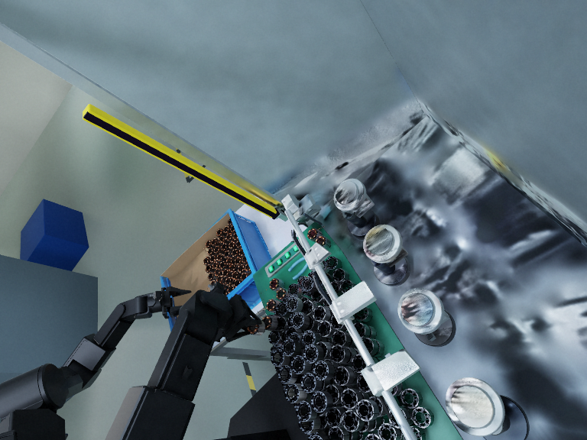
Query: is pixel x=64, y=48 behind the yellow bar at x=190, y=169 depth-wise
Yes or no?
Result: no
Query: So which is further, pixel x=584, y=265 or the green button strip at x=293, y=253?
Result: the green button strip at x=293, y=253
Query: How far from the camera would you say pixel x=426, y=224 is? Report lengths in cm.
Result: 87.6 cm
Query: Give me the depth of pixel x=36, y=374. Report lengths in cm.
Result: 87.5 cm
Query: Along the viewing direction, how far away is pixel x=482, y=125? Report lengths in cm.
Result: 64.3 cm
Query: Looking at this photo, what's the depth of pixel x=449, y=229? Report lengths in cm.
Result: 83.9 cm
